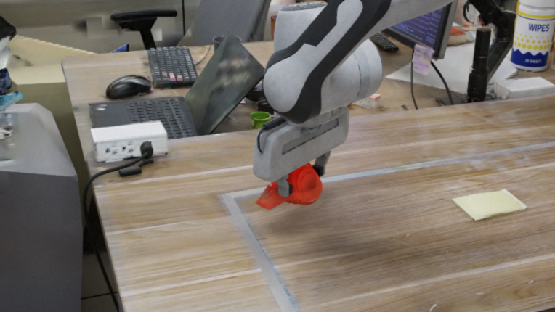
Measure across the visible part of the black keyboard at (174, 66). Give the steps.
Real size ≈ 12.1 cm
Edges: (150, 68), (194, 65)
Size in pixels = sqrt((194 - 150)^2 + (68 - 65)^2) = 44 px
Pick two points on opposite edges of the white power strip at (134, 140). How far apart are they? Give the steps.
Real size ≈ 14.2 cm
Edges: (92, 146), (166, 136)
Size in pixels = sqrt((166 - 92)^2 + (146 - 136)^2) = 75 px
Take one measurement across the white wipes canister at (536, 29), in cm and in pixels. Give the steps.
Real size ≈ 10.4 cm
Edges: (515, 26), (553, 32)
Size in pixels = sqrt((553 - 515)^2 + (32 - 26)^2) = 38 px
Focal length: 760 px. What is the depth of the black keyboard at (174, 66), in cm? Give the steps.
Distance from the camera = focal length * real size / size in pixels = 760 * 12.1 / 44 = 209.0 cm
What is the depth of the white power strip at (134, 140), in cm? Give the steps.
Distance from the camera = focal length * real size / size in pixels = 760 * 14.2 / 75 = 143.9 cm
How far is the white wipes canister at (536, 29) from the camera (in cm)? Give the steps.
Distance from the camera = focal length * real size / size in pixels = 760 * 10.4 / 38 = 208.0 cm
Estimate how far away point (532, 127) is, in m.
1.67
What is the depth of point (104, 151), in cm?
144.4
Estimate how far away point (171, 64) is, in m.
2.10
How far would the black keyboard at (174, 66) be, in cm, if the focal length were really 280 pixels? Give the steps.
Distance from the camera = focal length * real size / size in pixels = 280 * 12.1 / 44 = 77.0 cm
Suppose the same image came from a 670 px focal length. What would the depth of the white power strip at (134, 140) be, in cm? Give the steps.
Distance from the camera = focal length * real size / size in pixels = 670 * 14.2 / 75 = 126.9 cm
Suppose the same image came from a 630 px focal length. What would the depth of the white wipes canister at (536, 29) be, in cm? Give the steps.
Distance from the camera = focal length * real size / size in pixels = 630 * 10.4 / 38 = 172.4 cm
